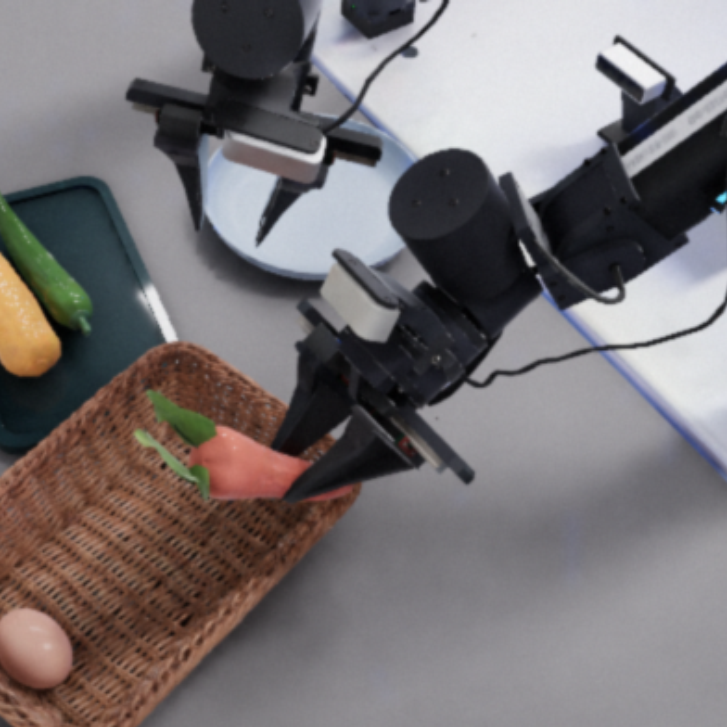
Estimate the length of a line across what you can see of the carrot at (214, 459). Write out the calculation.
True size ≈ 4.1 cm
Opposite edges: (200, 491), (229, 428)
Apparent size = √((229 − 200)² + (491 − 428)²) = 69 px
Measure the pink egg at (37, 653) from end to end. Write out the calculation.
True size ≈ 5.7 cm
Opposite edges: (2, 617), (62, 678)
Apparent size = √((62 − 2)² + (678 − 617)²) = 86 px
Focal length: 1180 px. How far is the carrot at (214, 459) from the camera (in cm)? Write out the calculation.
Depth = focal length × true size / apparent size = 1180 × 4.1 / 69 = 70.1 cm
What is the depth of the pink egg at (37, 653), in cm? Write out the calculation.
Depth = focal length × true size / apparent size = 1180 × 5.7 / 86 = 78.2 cm
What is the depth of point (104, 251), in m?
1.01
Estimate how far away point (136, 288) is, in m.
0.98
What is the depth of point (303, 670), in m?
0.80
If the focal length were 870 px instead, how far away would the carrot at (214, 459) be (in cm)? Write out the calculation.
Depth = focal length × true size / apparent size = 870 × 4.1 / 69 = 51.7 cm
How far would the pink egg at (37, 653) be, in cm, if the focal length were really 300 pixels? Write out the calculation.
Depth = focal length × true size / apparent size = 300 × 5.7 / 86 = 19.9 cm
